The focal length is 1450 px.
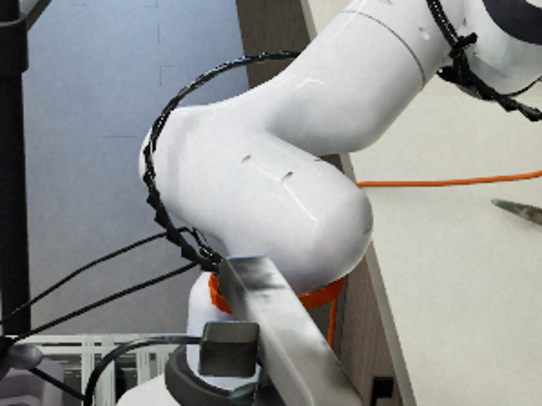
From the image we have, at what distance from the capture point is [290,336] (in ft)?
2.785

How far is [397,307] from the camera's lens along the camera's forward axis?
74.27 inches

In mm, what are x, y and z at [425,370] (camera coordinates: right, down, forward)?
(190, 206, 1771)

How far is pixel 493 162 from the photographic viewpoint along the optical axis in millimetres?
2244

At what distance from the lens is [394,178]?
2.181 metres

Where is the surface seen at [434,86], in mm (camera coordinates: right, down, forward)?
(277, -198, 2465)

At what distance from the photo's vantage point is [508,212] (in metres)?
2.113

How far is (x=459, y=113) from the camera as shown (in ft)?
7.815

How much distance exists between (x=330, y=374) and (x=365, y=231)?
1.597 feet

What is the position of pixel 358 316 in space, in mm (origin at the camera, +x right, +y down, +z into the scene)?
(133, 172, 2197)

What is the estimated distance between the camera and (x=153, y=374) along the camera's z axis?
169.8 centimetres

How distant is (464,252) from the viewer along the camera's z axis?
79.19 inches

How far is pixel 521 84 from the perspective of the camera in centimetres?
146.8
